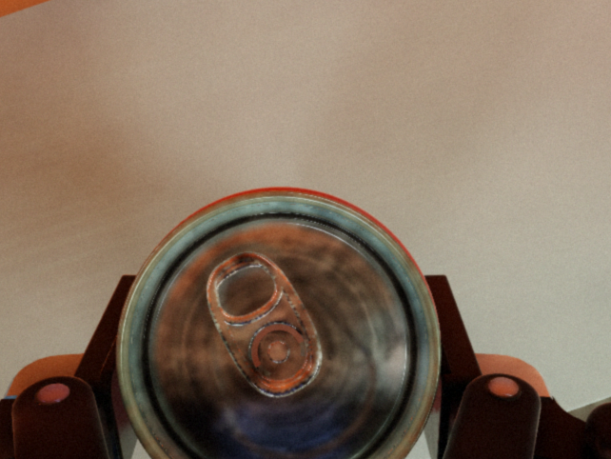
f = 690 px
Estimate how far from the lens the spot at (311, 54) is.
Depth: 25.0cm.
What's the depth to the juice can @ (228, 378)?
The camera is 11.4cm from the juice can @ (228, 378).
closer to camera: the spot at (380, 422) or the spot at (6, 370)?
the spot at (380, 422)
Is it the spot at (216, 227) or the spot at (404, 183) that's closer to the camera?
That would be the spot at (216, 227).
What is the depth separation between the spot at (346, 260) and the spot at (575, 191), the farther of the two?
Something like 12.6cm.
